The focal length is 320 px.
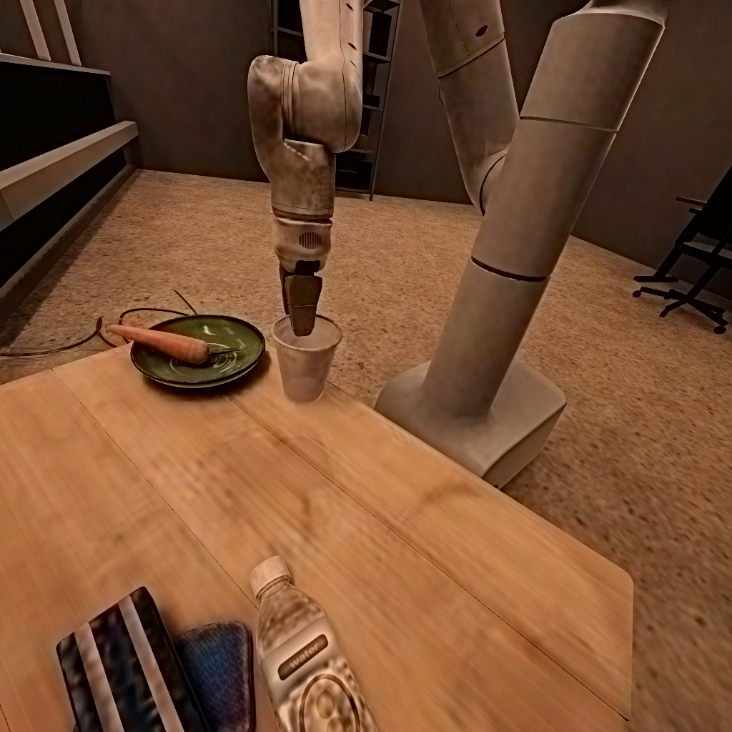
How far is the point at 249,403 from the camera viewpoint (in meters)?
0.507

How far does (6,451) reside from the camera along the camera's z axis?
1.266 feet

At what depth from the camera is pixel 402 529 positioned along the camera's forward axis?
1.272ft

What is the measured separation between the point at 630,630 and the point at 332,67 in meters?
0.669

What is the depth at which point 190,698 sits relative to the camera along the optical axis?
0.220m

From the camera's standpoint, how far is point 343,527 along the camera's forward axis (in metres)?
0.378

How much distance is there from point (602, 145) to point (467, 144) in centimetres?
23.1

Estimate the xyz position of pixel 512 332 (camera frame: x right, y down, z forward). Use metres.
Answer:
(0.284, -0.064, 0.626)

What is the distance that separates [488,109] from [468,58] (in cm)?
7.9

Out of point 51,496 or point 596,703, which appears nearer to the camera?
point 596,703

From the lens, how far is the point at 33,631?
269 millimetres

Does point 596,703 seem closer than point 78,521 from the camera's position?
Yes

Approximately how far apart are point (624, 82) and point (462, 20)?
0.257 metres

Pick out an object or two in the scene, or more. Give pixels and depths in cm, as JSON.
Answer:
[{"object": "translucent cup", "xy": [308, 385], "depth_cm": 49.3}, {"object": "white bottle", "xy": [288, 653], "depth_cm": 24.1}, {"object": "orange tapered cylinder", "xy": [188, 350], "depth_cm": 51.7}]

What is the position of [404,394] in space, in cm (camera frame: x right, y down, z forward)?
(10.4, 7.9, 87.8)

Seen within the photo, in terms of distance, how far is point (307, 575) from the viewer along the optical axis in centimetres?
33.3

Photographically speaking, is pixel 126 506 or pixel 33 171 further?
pixel 33 171

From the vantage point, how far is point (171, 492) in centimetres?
37.9
